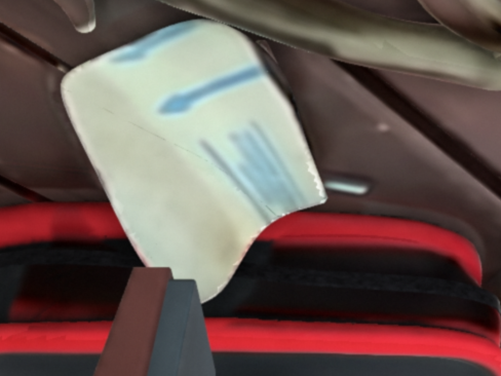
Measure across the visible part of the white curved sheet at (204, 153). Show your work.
True span ≈ 8.3 cm
Endpoints: (146, 35), (250, 246)
Span in pixels = √((250 − 146)² + (246 − 35)²) = 235 px
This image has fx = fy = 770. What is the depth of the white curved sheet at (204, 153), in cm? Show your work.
Depth = focal length × true span / span in pixels = 770 × 8.3 / 235 = 27.2 cm
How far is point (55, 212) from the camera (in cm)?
30.4
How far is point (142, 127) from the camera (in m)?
0.262
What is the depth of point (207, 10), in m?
0.209
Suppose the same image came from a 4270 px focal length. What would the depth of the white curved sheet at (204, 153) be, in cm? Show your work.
Depth = focal length × true span / span in pixels = 4270 × 8.3 / 235 = 150.8 cm
